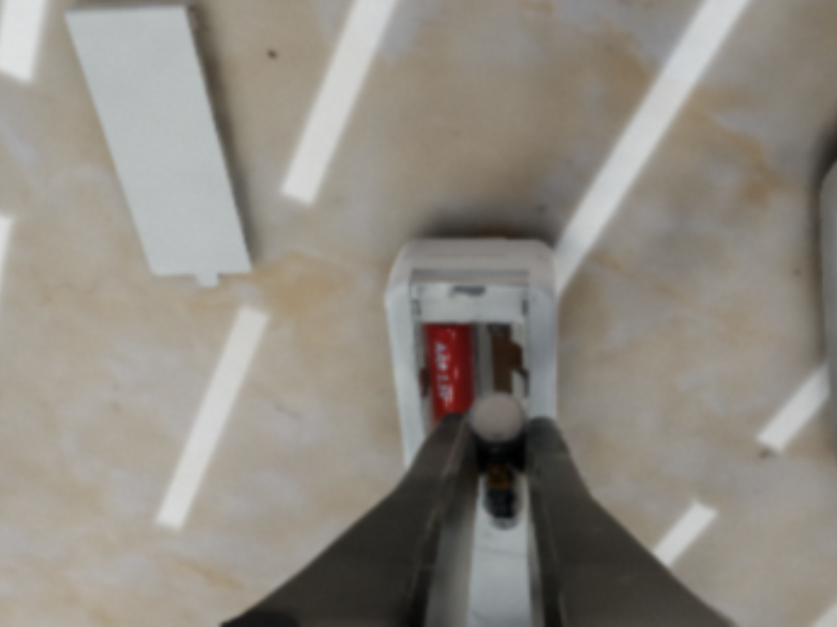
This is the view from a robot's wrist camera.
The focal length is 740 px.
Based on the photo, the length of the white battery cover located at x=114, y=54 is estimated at 61 mm.
